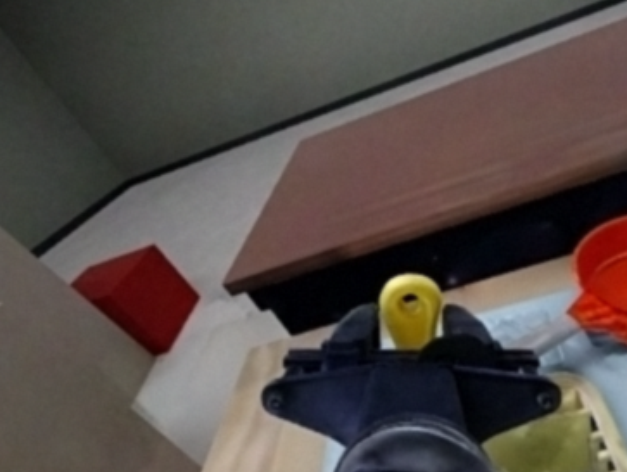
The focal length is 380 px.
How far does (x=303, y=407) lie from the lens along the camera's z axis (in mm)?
140

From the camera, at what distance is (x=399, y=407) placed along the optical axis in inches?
4.19

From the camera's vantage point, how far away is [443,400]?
0.350 ft

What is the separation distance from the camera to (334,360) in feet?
0.487

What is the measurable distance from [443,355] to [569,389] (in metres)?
0.104

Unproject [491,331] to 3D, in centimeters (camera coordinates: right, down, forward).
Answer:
(10.8, 5.6, 20.9)

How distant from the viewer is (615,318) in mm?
165

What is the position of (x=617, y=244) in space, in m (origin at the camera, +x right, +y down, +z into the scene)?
(0.206, 0.007, 0.214)

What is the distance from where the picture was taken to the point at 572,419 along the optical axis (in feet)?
0.554

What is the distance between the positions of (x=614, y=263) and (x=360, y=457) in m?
0.233

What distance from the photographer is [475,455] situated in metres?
0.082

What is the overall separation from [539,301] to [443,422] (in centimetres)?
19.1

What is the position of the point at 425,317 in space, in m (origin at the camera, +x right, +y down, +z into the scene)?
(0.057, 0.039, 0.178)

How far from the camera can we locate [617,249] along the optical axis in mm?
215

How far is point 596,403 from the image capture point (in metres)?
0.163

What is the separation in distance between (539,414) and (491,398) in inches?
0.69
